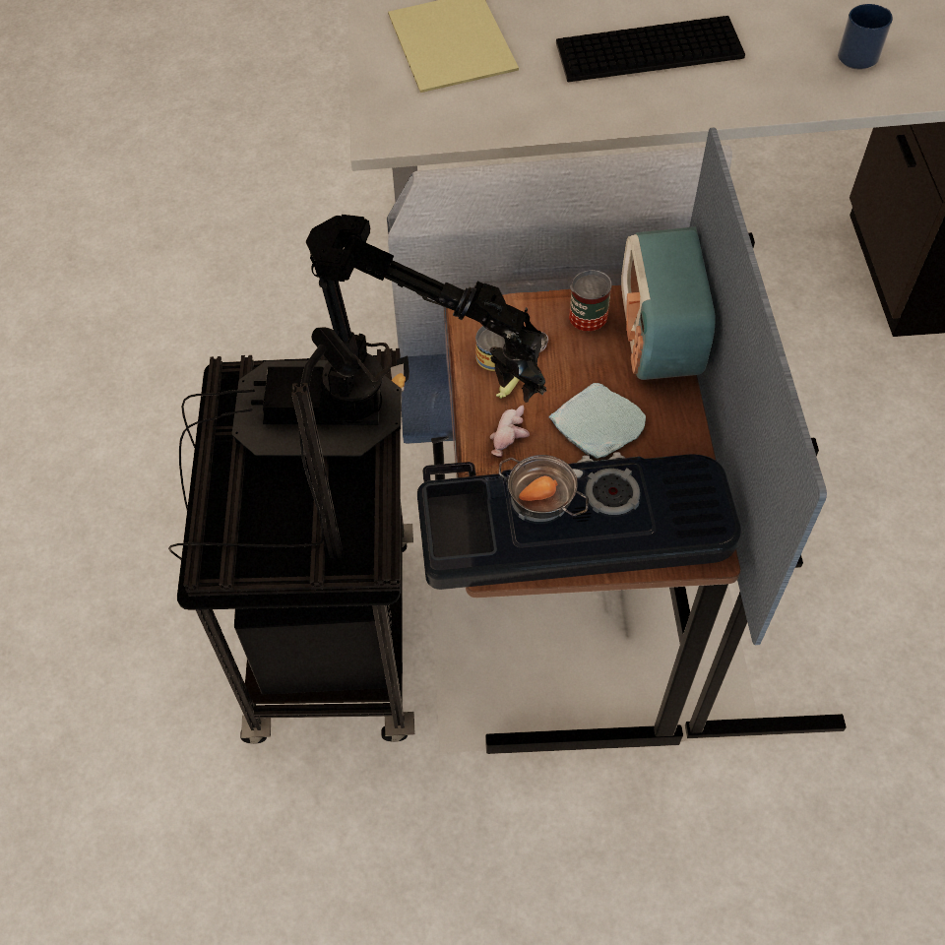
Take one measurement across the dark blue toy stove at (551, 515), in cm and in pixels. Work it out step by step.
Actual span ≈ 46.5 cm
Edge pixels: (420, 528), (733, 498)
Span in pixels = √((733 - 420)² + (528 - 498)²) = 314 px
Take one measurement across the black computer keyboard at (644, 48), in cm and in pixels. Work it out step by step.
Actual span ≈ 35.9 cm
Edge pixels: (561, 60), (738, 36)
Span in pixels = √((738 - 561)² + (60 - 36)²) = 179 px
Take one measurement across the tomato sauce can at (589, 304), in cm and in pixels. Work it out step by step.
Actual span ≈ 10.2 cm
Edge pixels: (589, 330), (591, 269)
Span in pixels = √((591 - 589)² + (330 - 269)²) = 61 px
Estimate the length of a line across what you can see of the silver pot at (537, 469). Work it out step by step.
Actual span ≈ 10.1 cm
Edge pixels: (508, 490), (577, 483)
Span in pixels = √((577 - 508)² + (490 - 483)²) = 69 px
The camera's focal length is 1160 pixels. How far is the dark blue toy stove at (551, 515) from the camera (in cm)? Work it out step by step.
Distance from the camera = focal length × actual span / span in pixels = 1160 × 46.5 / 314 = 171.8 cm
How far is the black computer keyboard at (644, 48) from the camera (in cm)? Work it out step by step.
Distance from the camera = focal length × actual span / span in pixels = 1160 × 35.9 / 179 = 232.6 cm
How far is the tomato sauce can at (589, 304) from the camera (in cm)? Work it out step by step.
Distance from the camera = focal length × actual span / span in pixels = 1160 × 10.2 / 61 = 194.0 cm
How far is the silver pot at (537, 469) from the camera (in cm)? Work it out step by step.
Distance from the camera = focal length × actual span / span in pixels = 1160 × 10.1 / 69 = 169.8 cm
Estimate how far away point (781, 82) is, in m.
2.29
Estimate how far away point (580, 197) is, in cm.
203.1
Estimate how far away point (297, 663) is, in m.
2.15
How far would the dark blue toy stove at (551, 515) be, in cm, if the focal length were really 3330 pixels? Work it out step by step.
Distance from the camera = focal length × actual span / span in pixels = 3330 × 46.5 / 314 = 493.1 cm
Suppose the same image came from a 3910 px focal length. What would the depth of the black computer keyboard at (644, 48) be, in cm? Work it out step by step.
Distance from the camera = focal length × actual span / span in pixels = 3910 × 35.9 / 179 = 784.2 cm
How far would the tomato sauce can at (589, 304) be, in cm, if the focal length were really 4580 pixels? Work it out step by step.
Distance from the camera = focal length × actual span / span in pixels = 4580 × 10.2 / 61 = 765.8 cm
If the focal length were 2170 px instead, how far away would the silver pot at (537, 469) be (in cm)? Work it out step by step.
Distance from the camera = focal length × actual span / span in pixels = 2170 × 10.1 / 69 = 317.6 cm
